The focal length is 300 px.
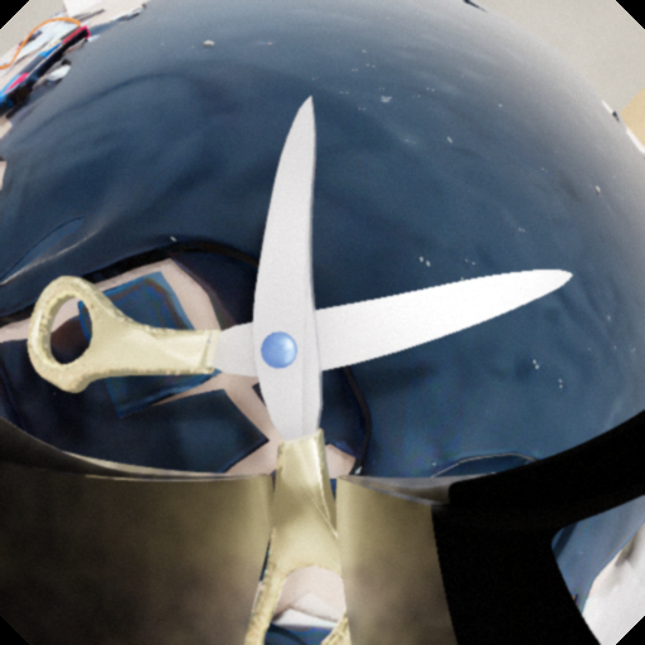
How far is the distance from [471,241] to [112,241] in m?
0.209

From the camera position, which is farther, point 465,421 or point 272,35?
point 272,35

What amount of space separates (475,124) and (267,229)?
0.233 m

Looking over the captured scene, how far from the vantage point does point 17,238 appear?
137 millimetres

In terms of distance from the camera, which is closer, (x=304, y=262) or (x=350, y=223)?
(x=304, y=262)

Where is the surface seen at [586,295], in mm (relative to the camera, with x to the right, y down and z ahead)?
(198, -20, 163)

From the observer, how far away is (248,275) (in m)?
0.149

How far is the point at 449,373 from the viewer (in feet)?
0.457

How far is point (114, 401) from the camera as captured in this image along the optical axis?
12.4 centimetres

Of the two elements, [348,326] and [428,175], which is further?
[428,175]

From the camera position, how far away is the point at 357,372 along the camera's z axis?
0.439 ft

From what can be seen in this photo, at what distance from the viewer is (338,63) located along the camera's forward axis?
19.7 cm

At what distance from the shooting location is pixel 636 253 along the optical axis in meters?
0.192

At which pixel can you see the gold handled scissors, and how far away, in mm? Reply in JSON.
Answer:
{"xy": [304, 510], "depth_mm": 66}

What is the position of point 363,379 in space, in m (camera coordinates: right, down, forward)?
(0.019, 0.026, 0.133)

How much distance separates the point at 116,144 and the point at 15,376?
0.177m

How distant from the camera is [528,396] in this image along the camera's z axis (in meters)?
0.139

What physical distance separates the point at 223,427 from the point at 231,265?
0.270ft
